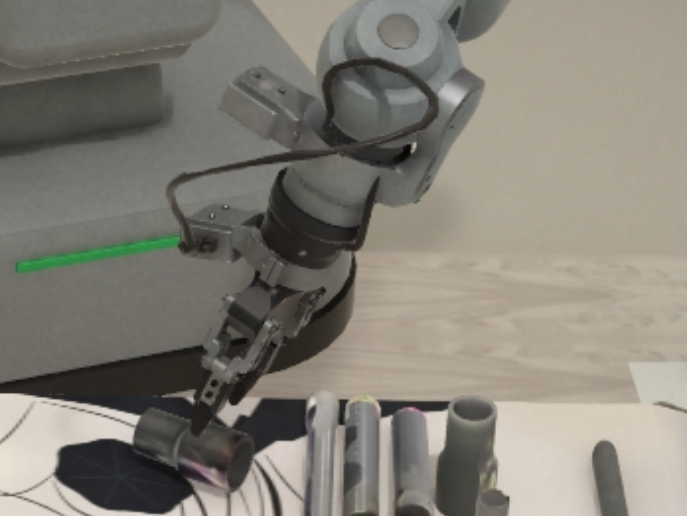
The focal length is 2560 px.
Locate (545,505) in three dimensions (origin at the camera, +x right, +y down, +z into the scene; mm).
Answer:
(144, 176, 1824)

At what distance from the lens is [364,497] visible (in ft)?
5.829

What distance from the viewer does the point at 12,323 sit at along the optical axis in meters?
2.238

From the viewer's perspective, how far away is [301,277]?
67.26 inches

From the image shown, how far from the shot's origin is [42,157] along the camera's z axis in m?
2.270

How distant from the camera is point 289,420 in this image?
189.7 cm

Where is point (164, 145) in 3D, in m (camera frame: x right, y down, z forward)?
(-0.161, -0.101, 2.302)

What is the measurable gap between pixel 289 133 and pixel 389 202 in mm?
81

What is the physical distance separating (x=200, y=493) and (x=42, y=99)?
575 mm

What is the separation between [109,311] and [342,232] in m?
0.627

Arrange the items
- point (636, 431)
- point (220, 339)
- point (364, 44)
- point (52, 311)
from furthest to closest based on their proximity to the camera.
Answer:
point (52, 311)
point (636, 431)
point (220, 339)
point (364, 44)

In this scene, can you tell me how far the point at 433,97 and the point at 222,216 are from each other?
25.4 cm

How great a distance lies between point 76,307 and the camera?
2255 mm

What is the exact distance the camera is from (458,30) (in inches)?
66.71

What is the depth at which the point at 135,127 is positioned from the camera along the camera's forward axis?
2.319m

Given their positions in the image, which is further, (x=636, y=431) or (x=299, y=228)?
(x=636, y=431)

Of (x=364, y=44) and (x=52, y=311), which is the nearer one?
(x=364, y=44)
